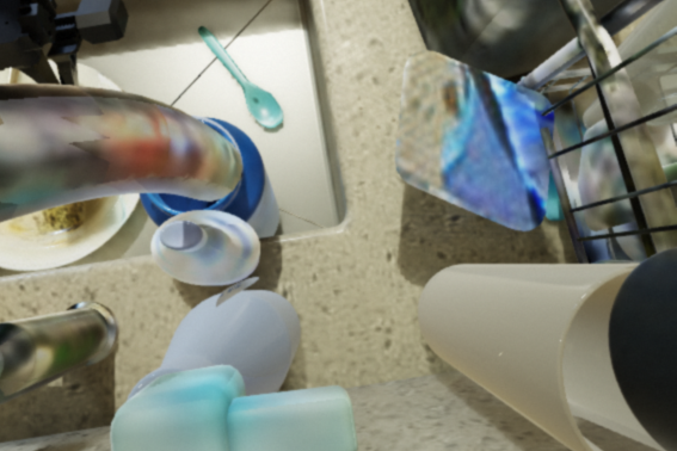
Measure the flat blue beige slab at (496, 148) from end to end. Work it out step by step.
Real span ≈ 11.9 cm
Opposite edges: (400, 111), (550, 170)
Span in the image = √((550 − 400)² + (170 − 111)²) = 161 px
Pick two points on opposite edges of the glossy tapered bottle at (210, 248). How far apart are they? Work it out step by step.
Real span ≈ 5.1 cm
Opposite edges: (188, 283), (233, 215)
Span in the image = √((233 − 188)² + (283 − 215)²) = 82 px
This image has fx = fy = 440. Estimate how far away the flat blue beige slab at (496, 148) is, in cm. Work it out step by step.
Depth = focal length × real span / span in the image = 440 × 11.9 / 161 = 32.5 cm
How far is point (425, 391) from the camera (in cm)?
34.0
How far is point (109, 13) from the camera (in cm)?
44.0
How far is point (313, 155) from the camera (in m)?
0.584
